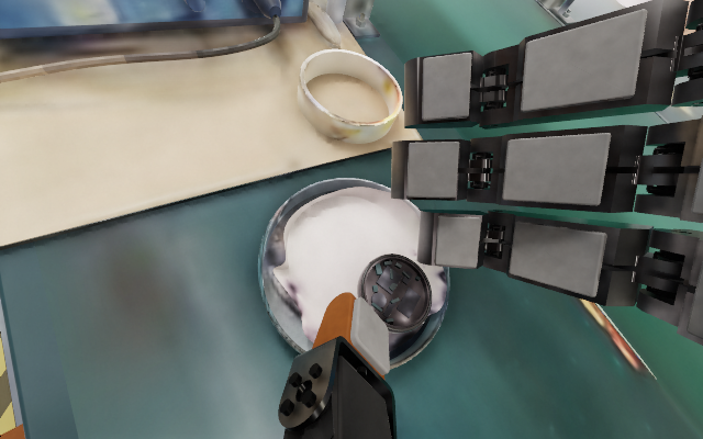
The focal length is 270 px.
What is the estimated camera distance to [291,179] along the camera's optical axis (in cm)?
19.5

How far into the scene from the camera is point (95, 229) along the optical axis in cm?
14.9

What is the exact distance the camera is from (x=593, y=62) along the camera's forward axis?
9.4 centimetres

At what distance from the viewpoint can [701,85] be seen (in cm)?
8.4

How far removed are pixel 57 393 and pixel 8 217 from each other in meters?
0.091

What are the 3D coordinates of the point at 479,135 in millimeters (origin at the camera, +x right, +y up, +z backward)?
(131, 86, -276)

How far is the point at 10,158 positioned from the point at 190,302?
0.128 metres

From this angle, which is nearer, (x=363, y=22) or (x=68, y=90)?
(x=68, y=90)

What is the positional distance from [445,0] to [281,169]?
39.0 centimetres

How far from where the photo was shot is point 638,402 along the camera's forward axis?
0.191m

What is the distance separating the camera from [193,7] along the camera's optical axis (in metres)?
0.201

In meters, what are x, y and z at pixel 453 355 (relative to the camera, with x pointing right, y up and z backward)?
(0.064, -0.086, -0.171)

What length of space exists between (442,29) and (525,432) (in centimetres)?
42.0

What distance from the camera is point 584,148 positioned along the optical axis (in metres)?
0.100

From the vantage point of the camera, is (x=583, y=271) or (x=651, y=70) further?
(x=583, y=271)

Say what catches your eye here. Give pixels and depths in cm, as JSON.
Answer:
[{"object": "thin cord", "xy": [183, 55], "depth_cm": 18.1}]

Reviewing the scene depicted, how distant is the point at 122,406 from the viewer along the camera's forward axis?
122 millimetres

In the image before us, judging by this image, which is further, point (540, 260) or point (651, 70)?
point (540, 260)
